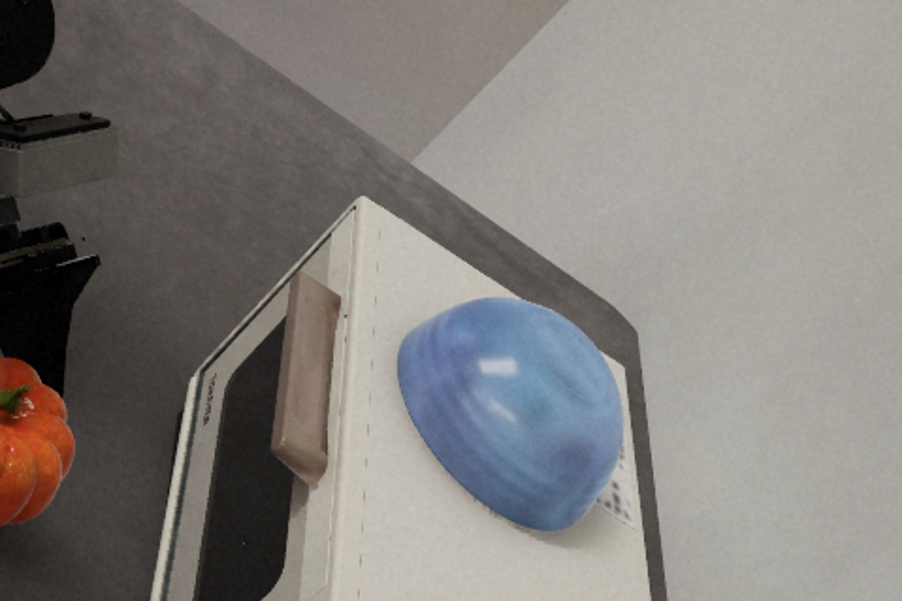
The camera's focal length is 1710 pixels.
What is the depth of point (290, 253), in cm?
126.5
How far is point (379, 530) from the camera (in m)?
0.78
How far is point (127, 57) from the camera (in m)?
1.28
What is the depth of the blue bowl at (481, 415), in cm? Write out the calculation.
Actual size ≈ 12.5 cm
Edges: (430, 316), (603, 489)
Apparent size = √((603 − 430)² + (489 − 316)²) = 245 px
Depth = focal length × actual size / apparent size = 1710 × 12.5 / 245 = 87.2 cm
